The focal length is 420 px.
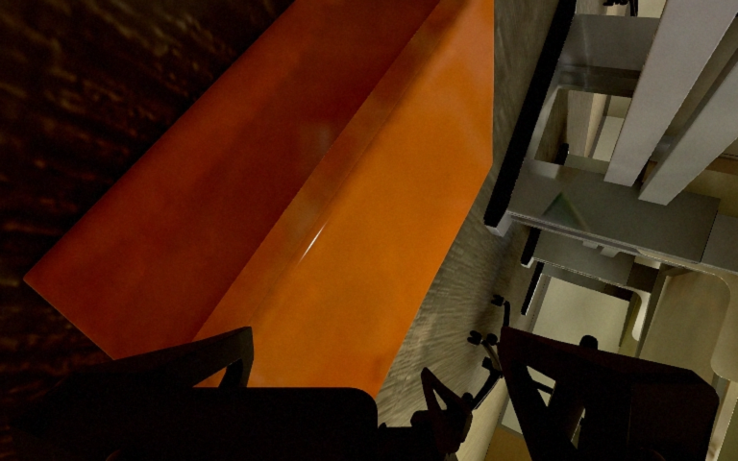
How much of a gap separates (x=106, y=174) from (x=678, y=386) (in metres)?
0.336

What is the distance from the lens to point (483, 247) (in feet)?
5.061

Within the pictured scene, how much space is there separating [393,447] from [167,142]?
37.9 centimetres

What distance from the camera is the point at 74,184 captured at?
28.3 cm

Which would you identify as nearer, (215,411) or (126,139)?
(215,411)

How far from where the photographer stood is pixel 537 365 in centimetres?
13.3

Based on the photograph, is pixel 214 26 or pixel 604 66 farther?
pixel 604 66

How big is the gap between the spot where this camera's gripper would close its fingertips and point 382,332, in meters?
0.228

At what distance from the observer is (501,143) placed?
1298 mm

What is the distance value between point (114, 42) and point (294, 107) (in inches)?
4.83

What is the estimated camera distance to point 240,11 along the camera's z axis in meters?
0.355

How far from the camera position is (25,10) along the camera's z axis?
234 mm

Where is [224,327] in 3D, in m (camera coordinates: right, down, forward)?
(-0.073, 0.049, 0.213)

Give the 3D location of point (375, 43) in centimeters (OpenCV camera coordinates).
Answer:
(0.5, -14.5, 32.5)

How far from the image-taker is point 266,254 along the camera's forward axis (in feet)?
0.756

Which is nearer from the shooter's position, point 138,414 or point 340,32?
point 138,414

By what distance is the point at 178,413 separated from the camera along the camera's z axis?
83mm

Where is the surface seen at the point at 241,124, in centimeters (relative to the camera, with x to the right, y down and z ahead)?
(-9.3, -7.8, 30.7)

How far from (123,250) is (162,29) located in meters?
0.163

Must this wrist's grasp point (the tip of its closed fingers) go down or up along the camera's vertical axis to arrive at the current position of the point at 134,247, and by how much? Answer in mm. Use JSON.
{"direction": "up", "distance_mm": 34}

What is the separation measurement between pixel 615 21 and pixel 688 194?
59.3 centimetres

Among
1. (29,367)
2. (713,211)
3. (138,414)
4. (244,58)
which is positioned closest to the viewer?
(138,414)

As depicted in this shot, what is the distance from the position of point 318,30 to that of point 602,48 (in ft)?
4.314

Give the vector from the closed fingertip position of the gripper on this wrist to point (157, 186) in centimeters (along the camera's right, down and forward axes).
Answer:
(-14.9, -7.5, 12.1)

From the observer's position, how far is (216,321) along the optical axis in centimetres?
21.4

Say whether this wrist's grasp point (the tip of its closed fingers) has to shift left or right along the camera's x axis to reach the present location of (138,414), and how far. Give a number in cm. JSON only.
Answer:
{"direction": "left", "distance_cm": 4.9}

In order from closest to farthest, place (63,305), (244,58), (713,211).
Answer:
(63,305)
(244,58)
(713,211)
